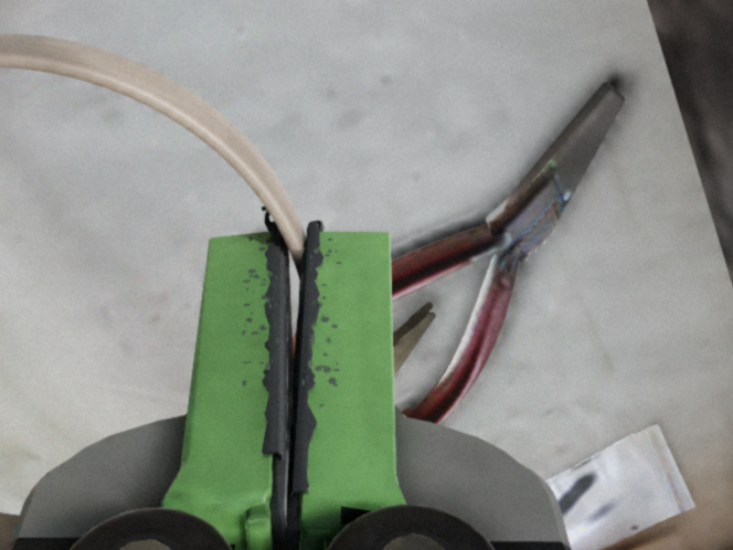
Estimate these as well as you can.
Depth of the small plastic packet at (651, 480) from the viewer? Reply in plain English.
It's 32.5 cm away.
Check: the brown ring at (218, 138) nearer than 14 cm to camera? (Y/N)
Y
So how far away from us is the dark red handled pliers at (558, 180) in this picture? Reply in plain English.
Maybe 25.6 cm.
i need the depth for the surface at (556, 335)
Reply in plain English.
The camera is 29.4 cm from the surface at (556, 335).
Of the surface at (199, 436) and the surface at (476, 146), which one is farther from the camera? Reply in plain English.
The farther one is the surface at (476, 146).
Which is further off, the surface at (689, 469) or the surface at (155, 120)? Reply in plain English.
The surface at (689, 469) sits farther back.
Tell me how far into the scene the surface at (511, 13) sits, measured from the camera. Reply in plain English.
The depth is 24.1 cm.
